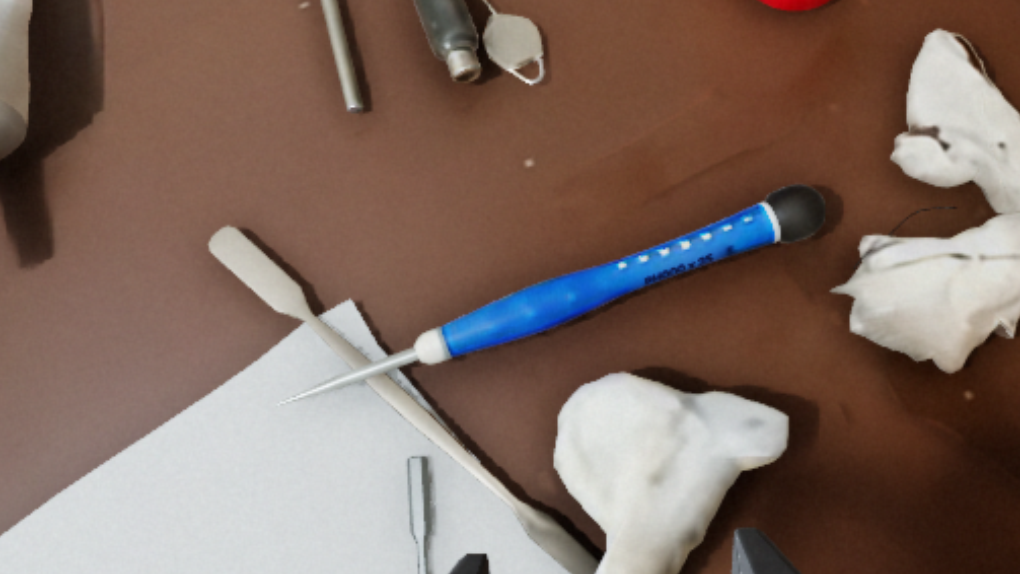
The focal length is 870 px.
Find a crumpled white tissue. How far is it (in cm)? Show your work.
Pixel: (656, 445)
Edges: (562, 411), (705, 531)
Span in the image = sqrt((705 - 562)^2 + (531 - 411)^2) = 187 px
Real span: about 3.7 cm
Depth = focal length * real span / span in the image = 870 * 3.7 / 187 = 17.2 cm
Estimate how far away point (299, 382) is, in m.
0.19
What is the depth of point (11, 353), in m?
0.20
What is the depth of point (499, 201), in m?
0.21
